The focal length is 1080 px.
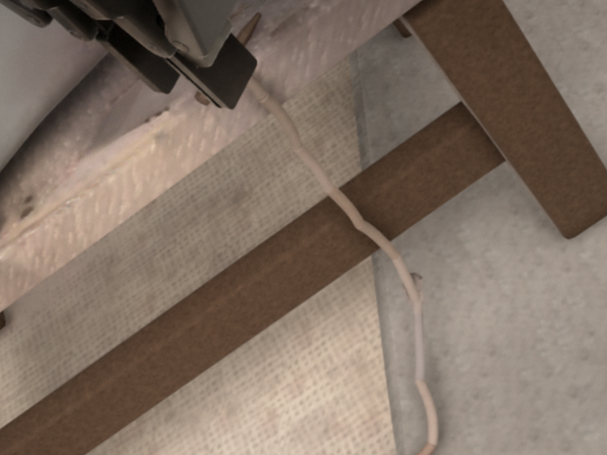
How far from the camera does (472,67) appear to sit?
0.560 m

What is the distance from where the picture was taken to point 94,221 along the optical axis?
539mm

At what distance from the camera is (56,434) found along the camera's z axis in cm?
64.9

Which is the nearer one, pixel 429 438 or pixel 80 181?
pixel 80 181

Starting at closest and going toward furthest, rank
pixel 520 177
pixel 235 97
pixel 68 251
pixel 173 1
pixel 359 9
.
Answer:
pixel 173 1, pixel 235 97, pixel 359 9, pixel 68 251, pixel 520 177

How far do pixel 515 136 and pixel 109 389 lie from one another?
276 mm

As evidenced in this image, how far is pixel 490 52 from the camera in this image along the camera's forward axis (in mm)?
558

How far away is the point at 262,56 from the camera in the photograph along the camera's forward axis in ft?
1.677

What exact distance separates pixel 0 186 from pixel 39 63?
0.233 ft

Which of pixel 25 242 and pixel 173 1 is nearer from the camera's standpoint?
pixel 173 1

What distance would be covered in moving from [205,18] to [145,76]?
80 millimetres

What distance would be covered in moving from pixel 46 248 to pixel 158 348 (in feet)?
0.392

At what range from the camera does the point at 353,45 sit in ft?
1.728

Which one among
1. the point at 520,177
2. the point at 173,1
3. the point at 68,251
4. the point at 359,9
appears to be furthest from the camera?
the point at 520,177

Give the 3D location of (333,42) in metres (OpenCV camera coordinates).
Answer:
(0.015, -0.089, 0.521)

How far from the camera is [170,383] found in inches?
25.88

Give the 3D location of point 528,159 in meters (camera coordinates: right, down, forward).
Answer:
(0.128, -0.039, 0.621)

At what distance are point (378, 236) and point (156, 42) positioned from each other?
0.985 ft

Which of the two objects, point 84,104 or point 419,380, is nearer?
point 84,104

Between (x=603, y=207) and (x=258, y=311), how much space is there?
222 millimetres

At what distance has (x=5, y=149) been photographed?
53.0 cm

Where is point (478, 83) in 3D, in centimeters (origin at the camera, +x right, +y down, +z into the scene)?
(9.1, -7.6, 56.9)

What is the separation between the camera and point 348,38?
523mm
